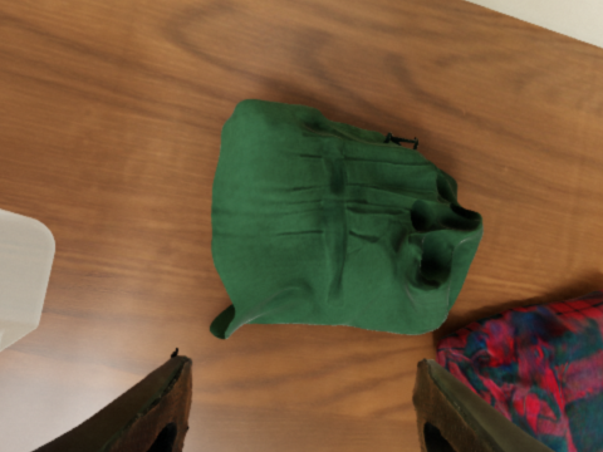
Operator: How far off is the surface at [454, 446] from the green folded cloth near [346, 236] in mm? Write numbers in words.
Robot: One hundred seventy-four millimetres.
Operator: Tell me whether the surface at [121, 247] is closer to the camera than the surface at [402, 39]. (yes/no)
Robot: Yes.
Operator: From where this photo was taken, how far away is the surface at [533, 215] in mm? Write numbers in words.
Robot: Three hundred twenty millimetres.
Operator: The surface at [121, 247] and the surface at [533, 215]: distance in mm? Write numbers in words.
Robot: Three hundred thirty-two millimetres.
Operator: Not the pixel distance, the real one: how far is the surface at [5, 39] from the surface at [538, 37] in mm? Write numbers in words.
Robot: Four hundred sixteen millimetres.
Operator: Tell me which of the green folded cloth near [346, 236] and the surface at [454, 446] is more distant from the lens.
Robot: The green folded cloth near [346, 236].
Operator: does the surface at [538, 37] sit further than 220 millimetres away from the lens
(yes/no)
Robot: Yes.
Operator: what depth is the surface at [469, 145] at
(Unit: mm) Write numbers in words.
Robot: Three hundred thirteen millimetres.
